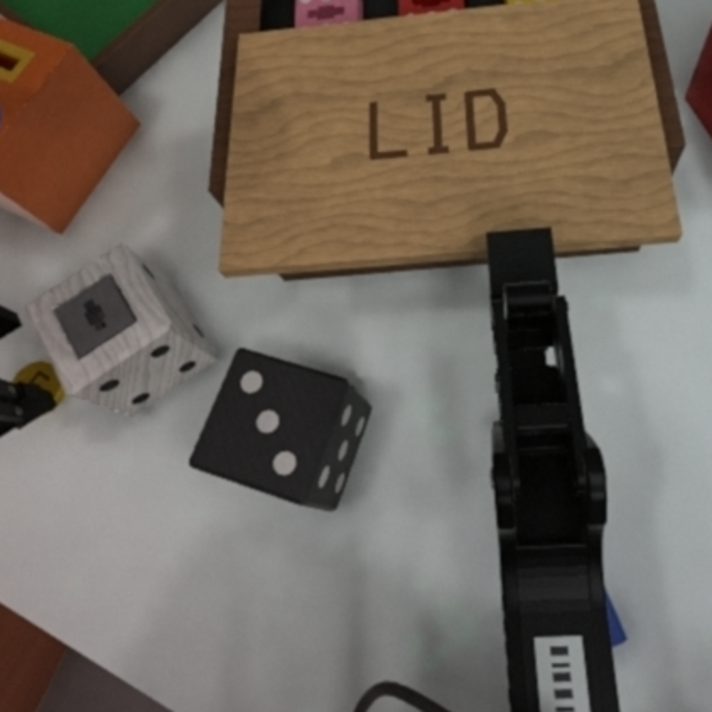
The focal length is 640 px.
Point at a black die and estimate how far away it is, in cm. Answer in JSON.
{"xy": [306, 459], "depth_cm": 22.9}
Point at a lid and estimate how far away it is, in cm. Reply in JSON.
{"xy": [432, 176], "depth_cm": 21.6}
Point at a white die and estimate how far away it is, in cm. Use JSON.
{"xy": [157, 360], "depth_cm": 26.7}
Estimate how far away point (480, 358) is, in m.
0.286
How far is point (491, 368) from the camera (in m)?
0.284
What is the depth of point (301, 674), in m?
0.250
